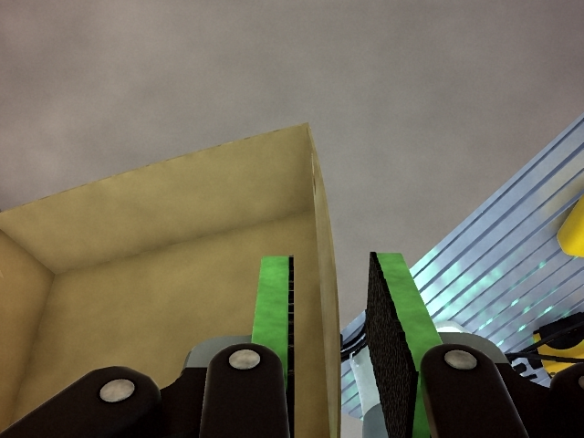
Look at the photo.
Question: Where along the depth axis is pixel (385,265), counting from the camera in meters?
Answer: About 0.119m

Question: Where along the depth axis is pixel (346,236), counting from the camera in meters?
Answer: About 0.374m

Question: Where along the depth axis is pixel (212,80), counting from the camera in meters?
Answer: About 0.298m

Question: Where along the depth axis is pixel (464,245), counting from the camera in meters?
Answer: About 0.547m

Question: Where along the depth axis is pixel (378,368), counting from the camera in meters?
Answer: About 0.114m

